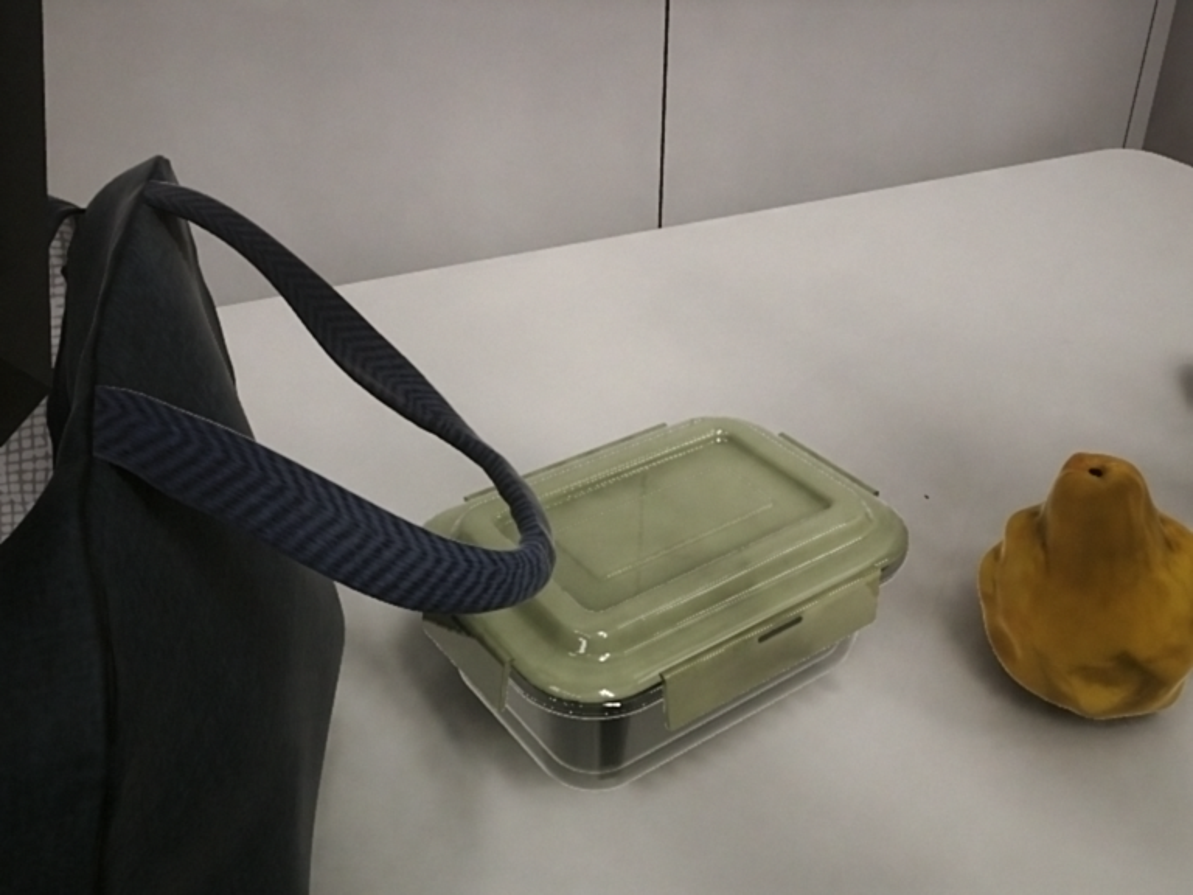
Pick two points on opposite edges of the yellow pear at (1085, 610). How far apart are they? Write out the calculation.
True size ≈ 8.3 cm
Edge pixels: (1085, 452), (1085, 716)
Apparent size = 716 - 452 = 264 px
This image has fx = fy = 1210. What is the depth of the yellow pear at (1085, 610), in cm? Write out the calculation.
Depth = focal length · true size / apparent size = 1210 · 8.3 / 264 = 38.0 cm
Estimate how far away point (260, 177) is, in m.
0.615
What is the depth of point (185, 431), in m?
0.199
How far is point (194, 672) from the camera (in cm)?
19.6
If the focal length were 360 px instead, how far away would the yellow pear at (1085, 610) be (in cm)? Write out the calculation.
Depth = focal length · true size / apparent size = 360 · 8.3 / 264 = 11.3 cm
